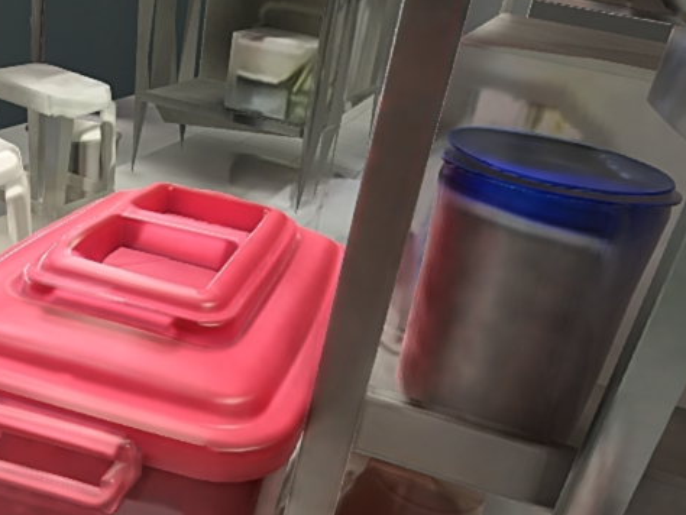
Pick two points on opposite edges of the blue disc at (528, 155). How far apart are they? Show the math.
Physical span: about 14.5 cm
Opposite edges: (447, 137), (675, 188)
Span in the image = sqrt((675 - 447)^2 + (188 - 137)^2) = 234 px
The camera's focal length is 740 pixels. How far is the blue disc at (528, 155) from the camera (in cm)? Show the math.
Distance = focal length * physical span / span in the image = 740 * 14.5 / 234 = 45.9 cm
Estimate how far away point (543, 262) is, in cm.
45.9
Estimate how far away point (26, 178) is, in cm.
142.1
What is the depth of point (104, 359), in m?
0.53
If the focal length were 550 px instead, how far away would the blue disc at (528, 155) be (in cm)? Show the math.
Distance = focal length * physical span / span in the image = 550 * 14.5 / 234 = 34.1 cm
